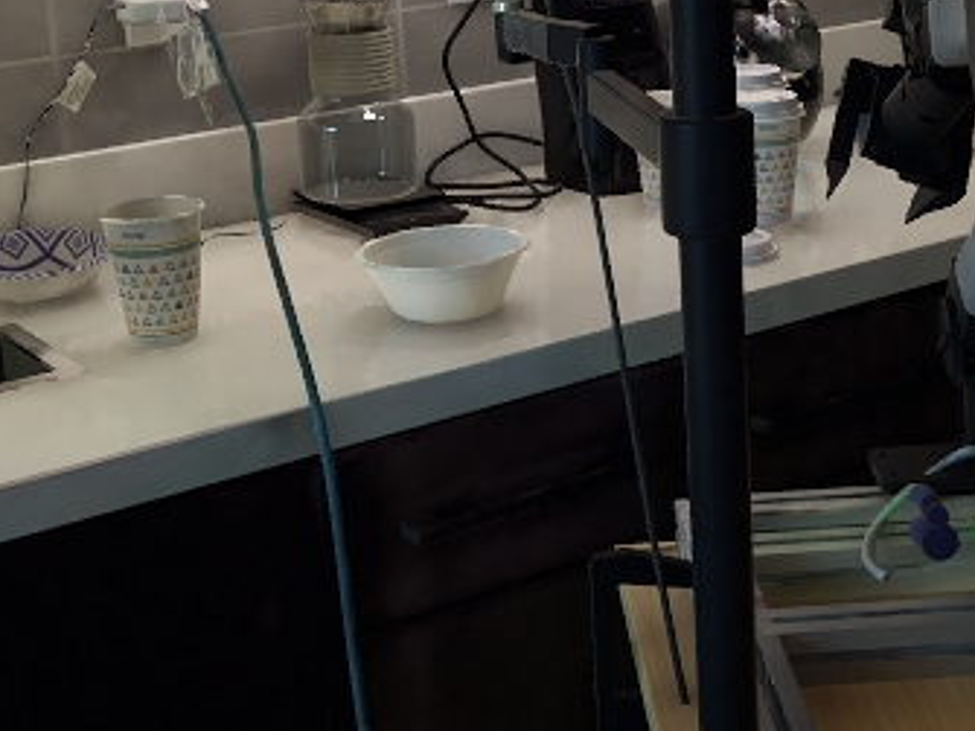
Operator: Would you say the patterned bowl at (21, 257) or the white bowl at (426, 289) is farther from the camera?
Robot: The patterned bowl
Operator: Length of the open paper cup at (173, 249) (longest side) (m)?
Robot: About 0.13 m
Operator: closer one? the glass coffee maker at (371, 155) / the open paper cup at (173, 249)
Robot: The open paper cup
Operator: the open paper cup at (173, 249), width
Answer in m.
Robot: About 0.07 m
